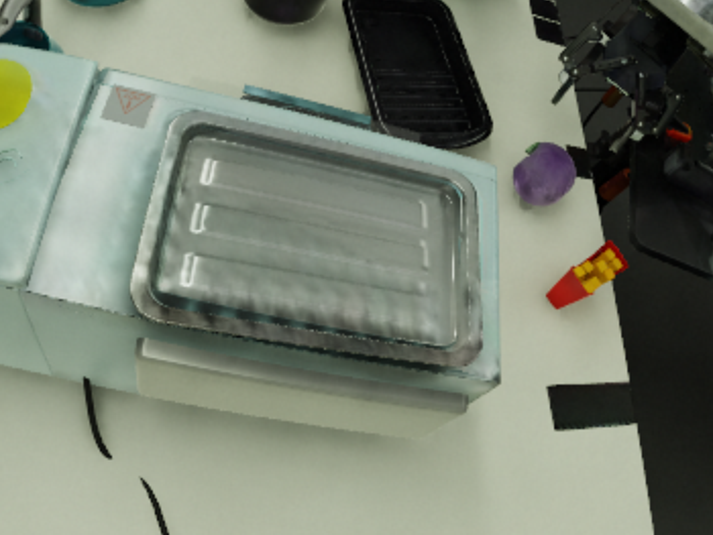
distant one of point (x=577, y=251), the silver tray located at (x=265, y=220): point (x=577, y=251)
closer to viewer point (x=300, y=458) vs the purple toy vegetable located at (x=555, y=171): point (x=300, y=458)
how much farther the black baking tray located at (x=396, y=23) is than point (x=601, y=344): 12 cm
camera range to the light blue toaster oven located at (x=33, y=220): 41 cm
direct distance the purple toy vegetable located at (x=555, y=171)–the light blue toaster oven located at (x=33, y=220): 56 cm
true distance the silver tray located at (x=265, y=220) to the black baking tray located at (x=396, y=23): 50 cm
depth at point (x=3, y=389): 56 cm
